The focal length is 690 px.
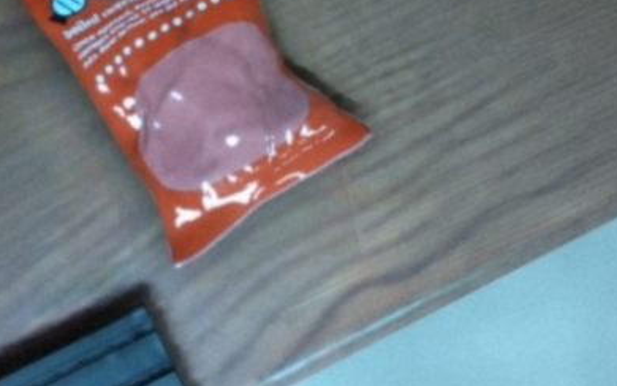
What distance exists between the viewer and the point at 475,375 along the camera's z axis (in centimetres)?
113.4

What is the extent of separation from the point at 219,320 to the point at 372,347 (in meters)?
0.806

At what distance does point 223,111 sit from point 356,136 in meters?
0.064

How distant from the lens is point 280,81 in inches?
12.64

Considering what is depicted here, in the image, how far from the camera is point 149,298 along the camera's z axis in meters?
0.327

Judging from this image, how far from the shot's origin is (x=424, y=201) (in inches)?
14.08

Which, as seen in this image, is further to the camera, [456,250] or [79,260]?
[456,250]

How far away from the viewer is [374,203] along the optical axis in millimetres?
352

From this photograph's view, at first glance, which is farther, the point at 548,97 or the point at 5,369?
the point at 548,97

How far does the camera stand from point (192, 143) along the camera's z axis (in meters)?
0.308

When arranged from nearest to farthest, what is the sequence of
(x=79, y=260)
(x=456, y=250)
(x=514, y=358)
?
(x=79, y=260), (x=456, y=250), (x=514, y=358)

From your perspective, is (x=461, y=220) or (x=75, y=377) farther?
(x=461, y=220)

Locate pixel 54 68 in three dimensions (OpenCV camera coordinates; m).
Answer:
(-0.122, -0.060, 0.326)

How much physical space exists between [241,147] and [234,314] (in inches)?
3.36

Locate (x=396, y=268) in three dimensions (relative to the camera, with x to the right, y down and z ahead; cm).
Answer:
(4.4, 3.8, 35.2)

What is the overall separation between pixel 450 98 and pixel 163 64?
14.9 centimetres

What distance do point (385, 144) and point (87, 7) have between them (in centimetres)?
15.8

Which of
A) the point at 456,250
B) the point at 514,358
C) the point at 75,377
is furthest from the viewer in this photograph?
the point at 514,358

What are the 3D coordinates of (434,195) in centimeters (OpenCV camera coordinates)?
(6.3, 0.1, 35.9)

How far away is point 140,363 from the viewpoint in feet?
0.999

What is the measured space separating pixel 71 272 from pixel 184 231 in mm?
62

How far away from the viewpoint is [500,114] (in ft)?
1.211

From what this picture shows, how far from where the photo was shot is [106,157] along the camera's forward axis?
32.8 centimetres
